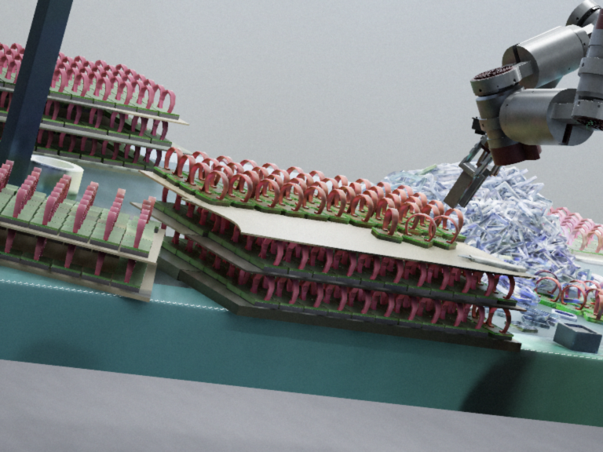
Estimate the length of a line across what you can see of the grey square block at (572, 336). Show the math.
True size ~ 7.6 cm
Edge pixels: (555, 331), (599, 344)
Apparent size = sqrt((599 - 555)**2 + (344 - 331)**2) = 46 px
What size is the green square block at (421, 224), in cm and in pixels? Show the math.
True size ~ 5.3 cm
Edge pixels: (415, 245), (425, 213)
Apparent size = sqrt((425 - 415)**2 + (245 - 213)**2) = 34 px
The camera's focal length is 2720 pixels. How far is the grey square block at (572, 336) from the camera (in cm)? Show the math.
Distance = focal length * true size / apparent size = 2720 * 7.6 / 46 = 449.4 cm
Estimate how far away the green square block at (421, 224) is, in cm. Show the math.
Distance = focal length * true size / apparent size = 2720 * 5.3 / 34 = 424.0 cm
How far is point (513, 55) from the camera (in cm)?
406.3
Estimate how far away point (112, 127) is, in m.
5.010
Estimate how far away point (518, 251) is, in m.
5.027
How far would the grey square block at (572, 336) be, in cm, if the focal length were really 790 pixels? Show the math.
Distance = focal length * true size / apparent size = 790 * 7.6 / 46 = 130.5 cm
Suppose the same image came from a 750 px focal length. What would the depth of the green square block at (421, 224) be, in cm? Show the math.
Distance = focal length * true size / apparent size = 750 * 5.3 / 34 = 116.9 cm
